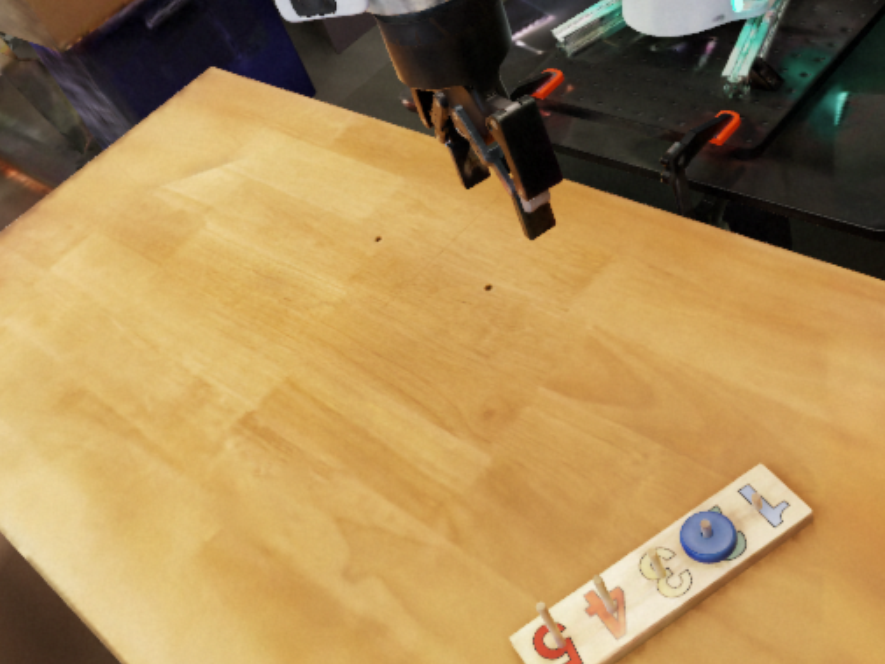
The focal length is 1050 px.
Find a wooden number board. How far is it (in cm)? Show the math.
Pixel: (594, 643)
Opposite edges: (639, 546), (686, 612)
Apparent span = sqrt((686 - 639)**2 + (612 - 546)**2) = 81 px
True span ~ 5.6 cm
Distance from the camera = focal length * true span / apparent span = 1050 * 5.6 / 81 = 72.6 cm
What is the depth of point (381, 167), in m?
1.161
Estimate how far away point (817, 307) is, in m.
0.837
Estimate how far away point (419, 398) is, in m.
0.906
